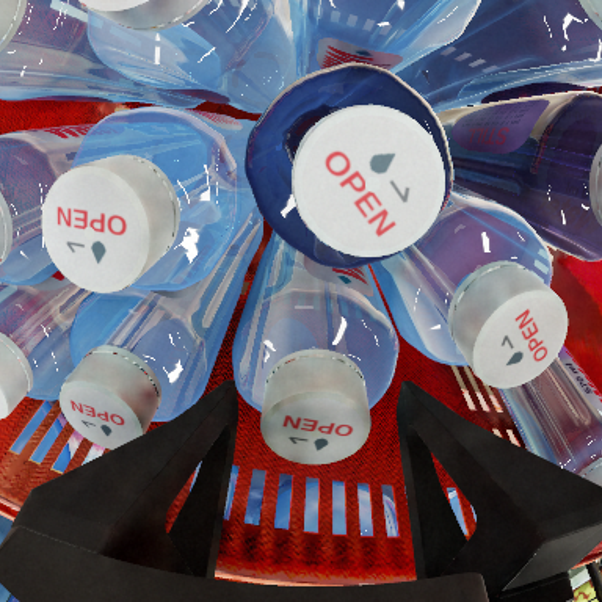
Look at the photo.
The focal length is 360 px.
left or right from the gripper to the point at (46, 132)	left
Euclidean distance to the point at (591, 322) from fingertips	9.8 in
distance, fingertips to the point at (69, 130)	5.6 in
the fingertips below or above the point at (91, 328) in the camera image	below
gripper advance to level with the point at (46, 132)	1.1 in
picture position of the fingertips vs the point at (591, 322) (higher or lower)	lower
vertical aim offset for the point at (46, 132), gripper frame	up 3.5 in
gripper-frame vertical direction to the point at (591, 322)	down
